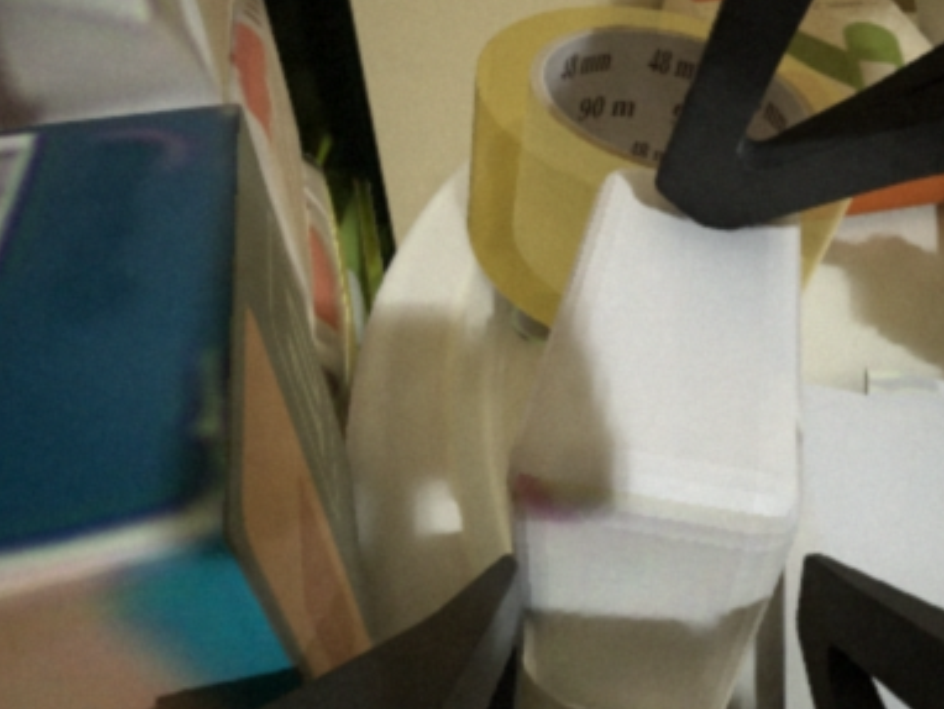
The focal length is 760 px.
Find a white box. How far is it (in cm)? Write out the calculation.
Location: (673, 411)
Opposite edges: (524, 411), (802, 495)
Span in the image = √((802 − 524)² + (495 − 411)²) = 290 px
True span ≈ 3.7 cm
Depth = focal length × true span / span in the image = 760 × 3.7 / 290 = 9.7 cm
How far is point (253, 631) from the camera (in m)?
0.065
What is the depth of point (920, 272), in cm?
24.4
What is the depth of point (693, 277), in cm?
11.9
